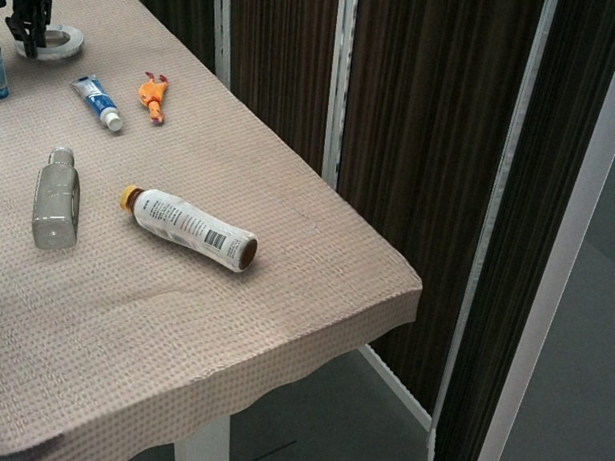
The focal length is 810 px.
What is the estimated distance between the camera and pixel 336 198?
132.2 centimetres

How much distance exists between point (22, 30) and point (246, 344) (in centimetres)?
79.9

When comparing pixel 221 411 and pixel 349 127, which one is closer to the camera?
pixel 221 411

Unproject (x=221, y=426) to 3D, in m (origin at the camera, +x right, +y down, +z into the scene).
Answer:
(-0.138, 0.315, 1.304)

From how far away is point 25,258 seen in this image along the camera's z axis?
3.801 feet

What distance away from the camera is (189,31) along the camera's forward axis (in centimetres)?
214.6

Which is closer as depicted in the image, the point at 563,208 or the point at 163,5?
the point at 563,208

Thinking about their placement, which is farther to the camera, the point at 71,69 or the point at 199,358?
the point at 71,69

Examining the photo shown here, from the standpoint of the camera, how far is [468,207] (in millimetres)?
1428

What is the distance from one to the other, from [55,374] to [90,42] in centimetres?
88.4

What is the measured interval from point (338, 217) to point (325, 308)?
0.676ft

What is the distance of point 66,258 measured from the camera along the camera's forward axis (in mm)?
1163

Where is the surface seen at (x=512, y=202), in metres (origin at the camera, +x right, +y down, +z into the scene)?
(0.303, -0.042, 1.199)

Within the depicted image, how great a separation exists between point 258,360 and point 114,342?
0.612ft

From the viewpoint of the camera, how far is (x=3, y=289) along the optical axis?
1108mm

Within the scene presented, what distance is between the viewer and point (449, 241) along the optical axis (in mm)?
1504

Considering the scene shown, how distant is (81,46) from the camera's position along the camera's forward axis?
1.60 metres
